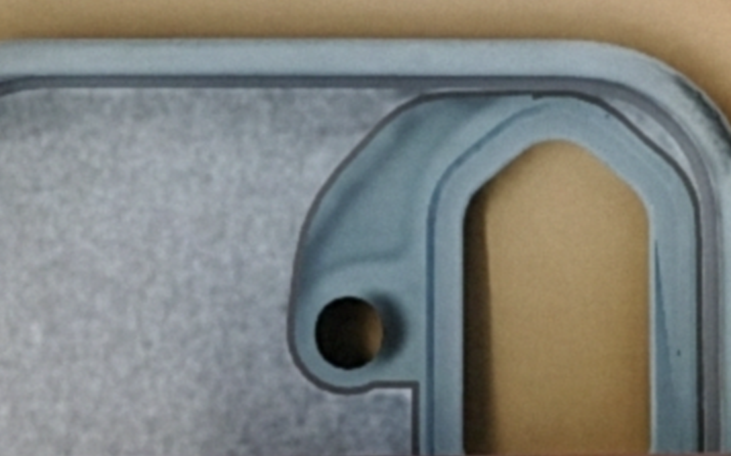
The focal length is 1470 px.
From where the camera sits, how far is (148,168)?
0.130 m

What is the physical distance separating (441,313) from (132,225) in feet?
0.093

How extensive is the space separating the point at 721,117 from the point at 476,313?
1.21 inches

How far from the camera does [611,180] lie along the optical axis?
13.3cm

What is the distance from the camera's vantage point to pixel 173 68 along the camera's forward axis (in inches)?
4.76

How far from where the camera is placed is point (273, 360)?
0.129m

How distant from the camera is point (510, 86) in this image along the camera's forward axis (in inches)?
5.04

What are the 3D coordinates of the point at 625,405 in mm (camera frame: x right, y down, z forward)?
(24, 16, 135)

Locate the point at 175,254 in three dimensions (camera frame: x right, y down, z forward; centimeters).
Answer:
(-1.7, 0.2, 13.0)

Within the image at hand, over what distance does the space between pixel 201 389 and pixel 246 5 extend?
0.113 feet

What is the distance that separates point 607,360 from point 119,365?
0.044 m

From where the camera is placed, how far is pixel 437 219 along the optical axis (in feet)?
0.428

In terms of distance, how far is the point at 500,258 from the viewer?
0.135 meters

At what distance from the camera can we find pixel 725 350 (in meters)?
0.117

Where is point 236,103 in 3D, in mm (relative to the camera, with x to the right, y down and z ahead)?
(-11, -11, 130)

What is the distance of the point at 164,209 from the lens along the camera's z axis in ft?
0.426
